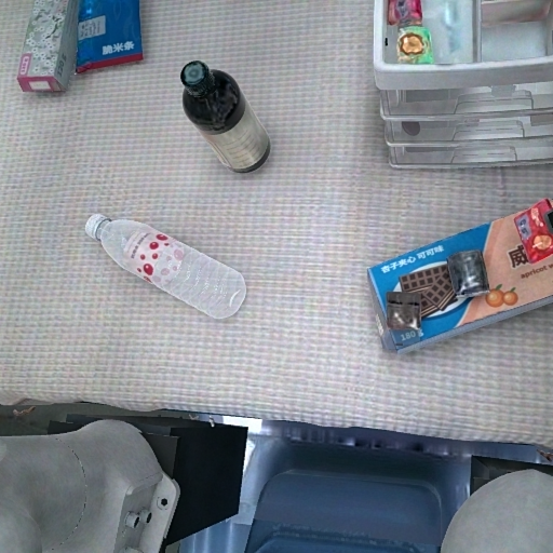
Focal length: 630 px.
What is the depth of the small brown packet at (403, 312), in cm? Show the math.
True size ~ 6.1 cm
Opposite edges: (403, 291), (403, 349)
Size in the image = 349 - 291 = 58 px
Depth = focal length * true size / size in the image = 630 * 6.1 / 58 = 66.3 cm
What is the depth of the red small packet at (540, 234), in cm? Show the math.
True size ~ 4.7 cm
Opposite edges: (530, 207), (548, 255)
Size in the image = sqrt((548 - 530)**2 + (255 - 207)**2) = 51 px
Depth = focal length * true size / size in the image = 630 * 4.7 / 51 = 58.1 cm
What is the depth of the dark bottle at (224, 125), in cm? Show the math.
True size ~ 6.3 cm
Opposite edges: (205, 140), (250, 107)
Size in the image = sqrt((250 - 205)**2 + (140 - 107)**2) = 56 px
Depth = focal length * true size / size in the image = 630 * 6.3 / 56 = 70.9 cm
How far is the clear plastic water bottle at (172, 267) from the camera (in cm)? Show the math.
True size ~ 20.2 cm
Opposite edges: (98, 228), (241, 303)
Size in the image = sqrt((241 - 98)**2 + (303 - 228)**2) = 161 px
Depth = focal length * true size / size in the image = 630 * 20.2 / 161 = 79.0 cm
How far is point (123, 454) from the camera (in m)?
0.689
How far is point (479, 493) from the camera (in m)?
0.340
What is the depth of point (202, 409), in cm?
74.5
